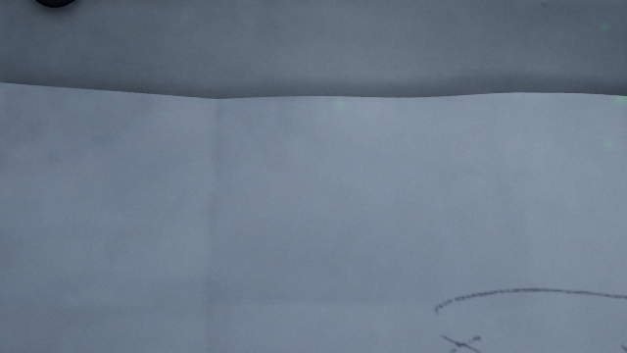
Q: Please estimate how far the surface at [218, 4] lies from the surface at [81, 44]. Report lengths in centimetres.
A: 4.0 cm
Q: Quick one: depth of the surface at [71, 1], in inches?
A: 7.3 in
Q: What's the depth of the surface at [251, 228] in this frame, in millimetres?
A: 158 mm
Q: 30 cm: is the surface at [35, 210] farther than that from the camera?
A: no
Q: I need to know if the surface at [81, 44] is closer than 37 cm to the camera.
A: yes
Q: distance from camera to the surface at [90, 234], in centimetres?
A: 15.0 cm
